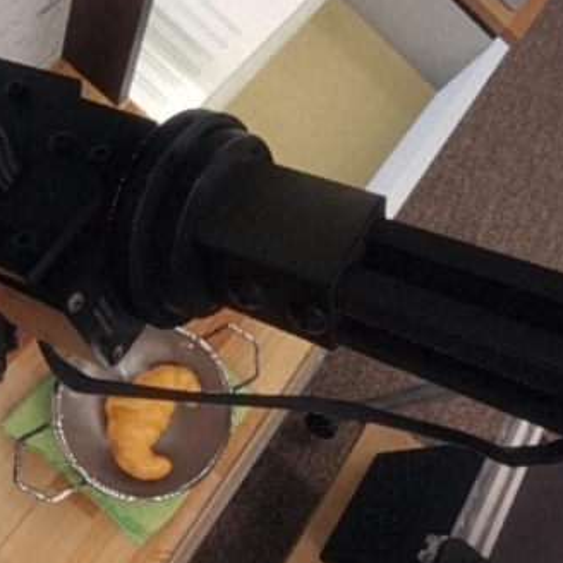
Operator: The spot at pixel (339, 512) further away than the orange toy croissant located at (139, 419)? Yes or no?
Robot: Yes
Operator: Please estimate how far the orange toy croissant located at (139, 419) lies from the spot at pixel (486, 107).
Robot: 1253 mm
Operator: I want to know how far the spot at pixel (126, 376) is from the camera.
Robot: 350 mm
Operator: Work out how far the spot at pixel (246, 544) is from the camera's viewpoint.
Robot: 881 mm
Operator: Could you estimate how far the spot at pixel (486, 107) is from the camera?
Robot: 1387 mm
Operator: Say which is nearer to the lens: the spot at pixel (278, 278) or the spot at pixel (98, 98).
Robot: The spot at pixel (278, 278)
